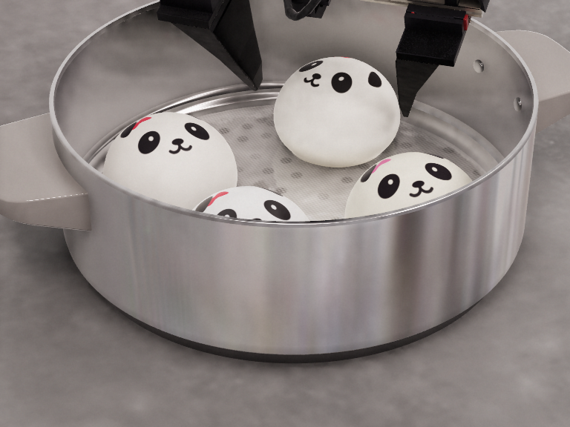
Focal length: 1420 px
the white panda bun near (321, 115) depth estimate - 758 mm
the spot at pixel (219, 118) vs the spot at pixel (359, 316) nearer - The spot at pixel (359, 316)
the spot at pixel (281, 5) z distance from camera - 803 mm
